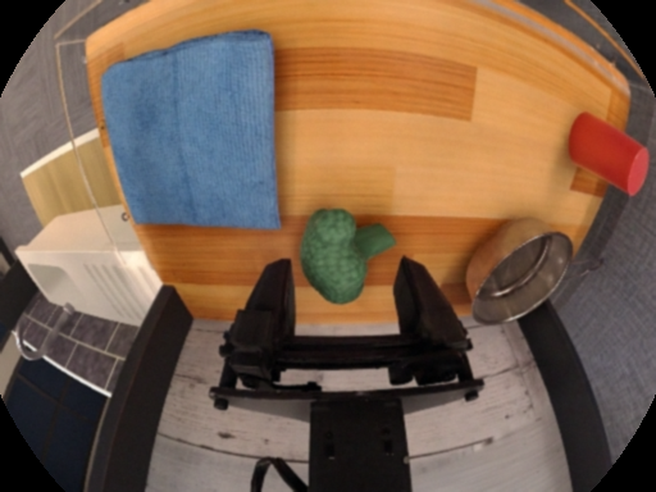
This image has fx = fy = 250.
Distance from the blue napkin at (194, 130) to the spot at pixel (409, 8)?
118 mm.
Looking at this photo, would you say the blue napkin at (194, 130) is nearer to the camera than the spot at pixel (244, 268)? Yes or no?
Yes.
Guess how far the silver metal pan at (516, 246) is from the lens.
120 mm.
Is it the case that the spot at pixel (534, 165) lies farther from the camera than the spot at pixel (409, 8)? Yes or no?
Yes.
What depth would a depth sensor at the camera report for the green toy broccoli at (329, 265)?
108 mm.
